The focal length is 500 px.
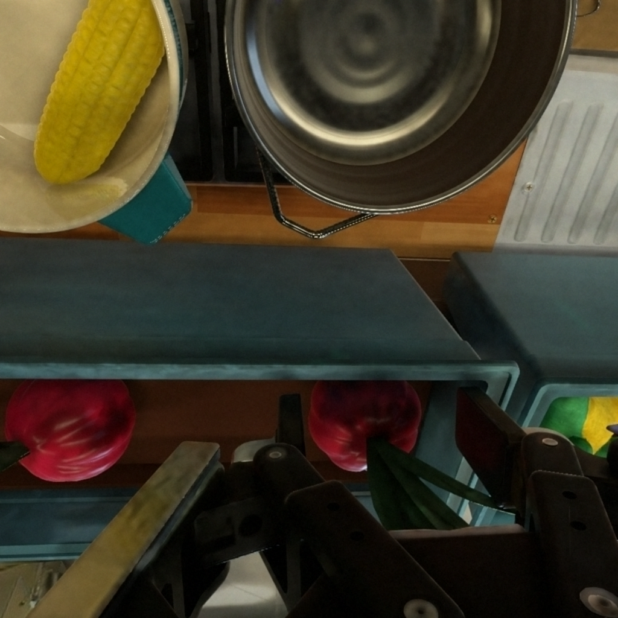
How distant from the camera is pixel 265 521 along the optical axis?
117mm

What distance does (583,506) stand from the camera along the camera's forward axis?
9.2 cm

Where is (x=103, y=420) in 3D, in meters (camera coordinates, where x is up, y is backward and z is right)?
(-0.037, -0.166, -0.068)

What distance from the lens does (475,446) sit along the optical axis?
0.501 feet

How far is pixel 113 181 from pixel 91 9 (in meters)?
0.065

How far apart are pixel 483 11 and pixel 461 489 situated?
19.9 centimetres

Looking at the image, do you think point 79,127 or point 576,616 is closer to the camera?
point 576,616

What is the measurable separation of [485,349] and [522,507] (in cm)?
10.2

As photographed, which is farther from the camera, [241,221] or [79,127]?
[241,221]

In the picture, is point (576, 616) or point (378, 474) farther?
point (378, 474)

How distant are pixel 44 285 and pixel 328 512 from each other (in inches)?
6.52

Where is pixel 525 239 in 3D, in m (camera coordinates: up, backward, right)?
(0.045, -0.329, 0.141)

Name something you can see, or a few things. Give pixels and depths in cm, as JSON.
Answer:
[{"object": "yellow toy corn", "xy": [131, 35], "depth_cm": 18.9}]

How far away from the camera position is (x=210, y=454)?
0.113 meters

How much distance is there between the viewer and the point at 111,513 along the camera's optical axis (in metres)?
0.211

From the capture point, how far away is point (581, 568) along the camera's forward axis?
0.253ft

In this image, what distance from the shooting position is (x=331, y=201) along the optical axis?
0.202 m

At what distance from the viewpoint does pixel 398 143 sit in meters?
0.249
